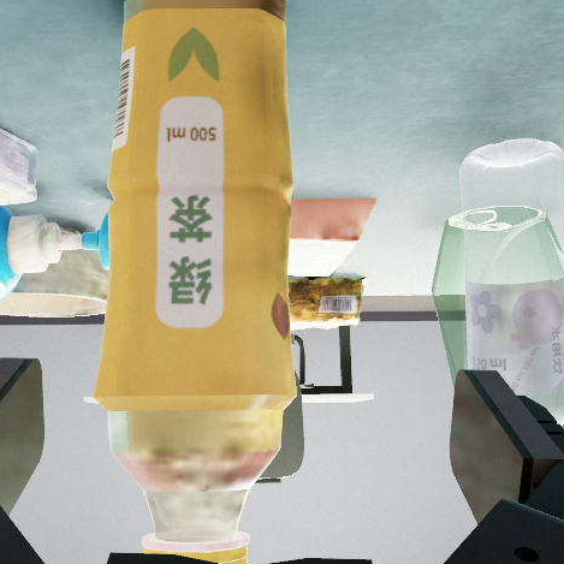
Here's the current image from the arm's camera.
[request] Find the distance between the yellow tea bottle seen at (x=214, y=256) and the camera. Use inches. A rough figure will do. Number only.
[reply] 9
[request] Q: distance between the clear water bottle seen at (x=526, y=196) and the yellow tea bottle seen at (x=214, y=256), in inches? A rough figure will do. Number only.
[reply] 9
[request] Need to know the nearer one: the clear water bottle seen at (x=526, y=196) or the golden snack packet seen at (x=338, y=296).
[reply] clear water bottle
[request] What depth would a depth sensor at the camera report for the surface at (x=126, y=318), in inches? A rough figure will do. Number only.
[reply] 8
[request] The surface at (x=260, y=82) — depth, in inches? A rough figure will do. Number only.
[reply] 9
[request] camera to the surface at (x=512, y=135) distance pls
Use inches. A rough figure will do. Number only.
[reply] 15
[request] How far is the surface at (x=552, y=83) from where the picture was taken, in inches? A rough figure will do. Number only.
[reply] 13
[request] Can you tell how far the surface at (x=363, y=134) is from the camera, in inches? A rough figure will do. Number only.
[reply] 15
